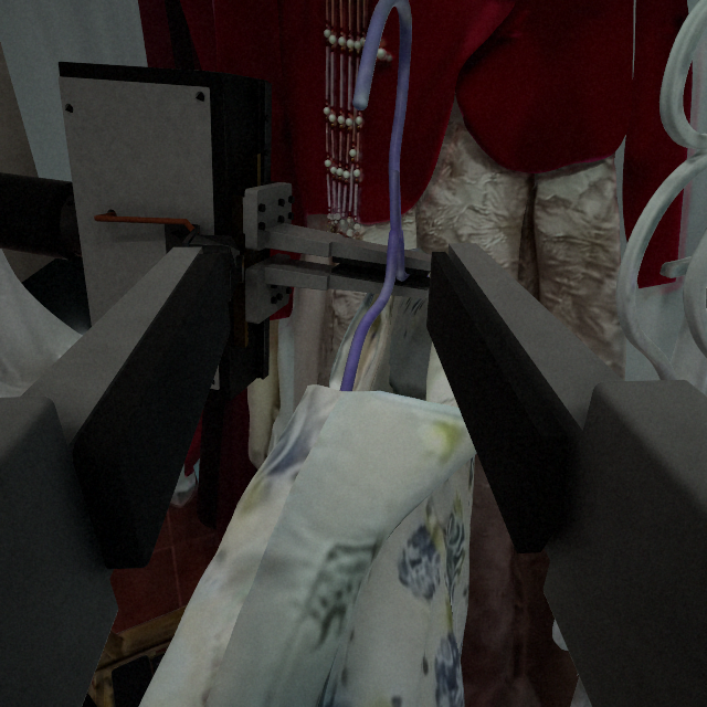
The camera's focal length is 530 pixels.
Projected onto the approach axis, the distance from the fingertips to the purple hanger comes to 0.077 m.
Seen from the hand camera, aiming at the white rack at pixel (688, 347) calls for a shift down.
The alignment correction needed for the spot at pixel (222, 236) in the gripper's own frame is 0.046 m to the left and 0.036 m down.
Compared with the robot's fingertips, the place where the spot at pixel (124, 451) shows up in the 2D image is lower.
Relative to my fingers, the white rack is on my right.
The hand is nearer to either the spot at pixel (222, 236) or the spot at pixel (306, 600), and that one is the spot at pixel (306, 600).
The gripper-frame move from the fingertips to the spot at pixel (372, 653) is 0.012 m to the right, 0.147 m down and 0.037 m forward.
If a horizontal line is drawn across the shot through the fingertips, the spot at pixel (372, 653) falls below it.
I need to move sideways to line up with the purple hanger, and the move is 0.006 m to the right.
